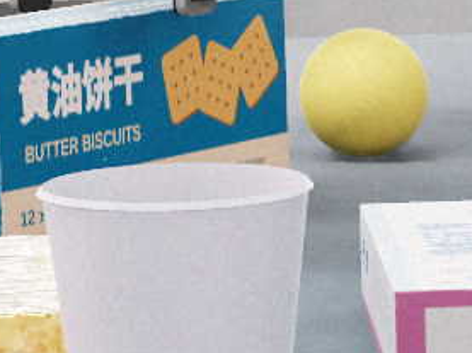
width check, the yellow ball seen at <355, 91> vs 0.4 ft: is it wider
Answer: Nope
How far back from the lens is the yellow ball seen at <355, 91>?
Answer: 5.7 ft
